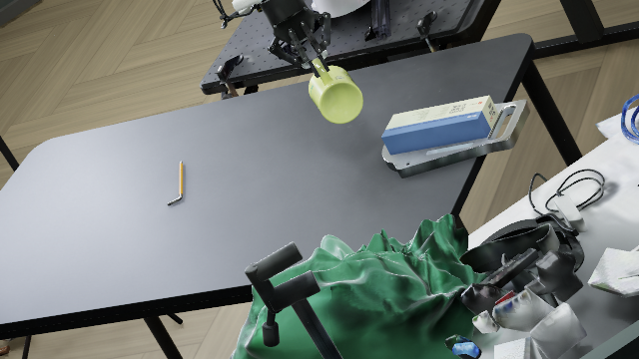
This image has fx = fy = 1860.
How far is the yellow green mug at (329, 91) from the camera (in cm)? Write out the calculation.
Real span ≈ 8.4 cm
Opposite edges: (314, 102), (351, 77)
Span in pixels = sqrt((351 - 314)^2 + (102 - 77)^2) = 45 px
Distance from the camera = focal length * real span / span in pixels = 1860 * 8.4 / 45 = 347.2 cm
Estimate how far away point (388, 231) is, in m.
3.259
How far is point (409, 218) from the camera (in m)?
3.262
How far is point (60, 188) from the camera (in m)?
4.046
